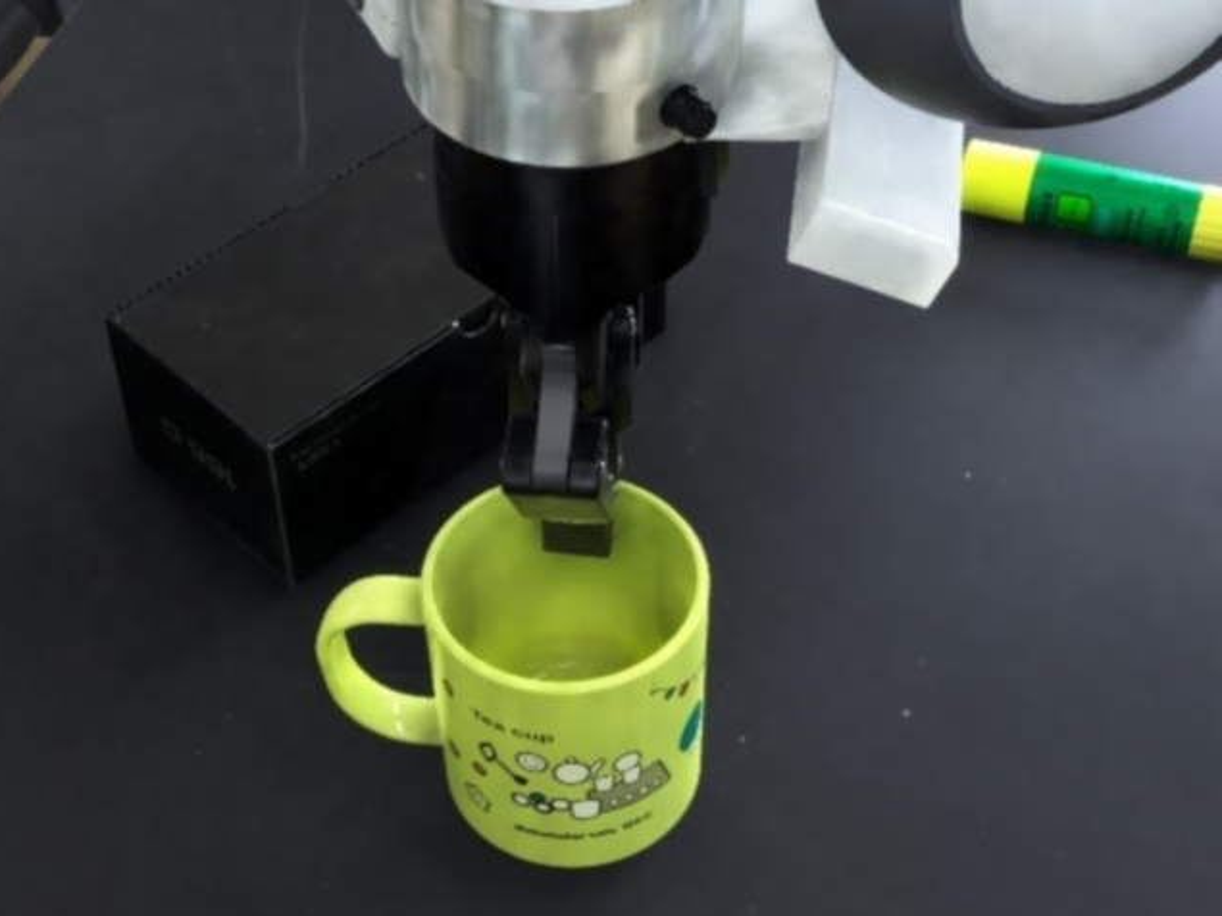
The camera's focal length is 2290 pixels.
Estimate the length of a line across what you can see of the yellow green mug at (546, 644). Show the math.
Actual size ≈ 11.7 cm
Edges: (433, 541), (698, 782)
Size in pixels = sqrt((698 - 433)^2 + (782 - 541)^2) = 358 px
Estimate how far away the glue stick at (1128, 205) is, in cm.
92.2
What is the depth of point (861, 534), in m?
0.865
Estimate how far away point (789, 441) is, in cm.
89.9
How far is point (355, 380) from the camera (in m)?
0.823
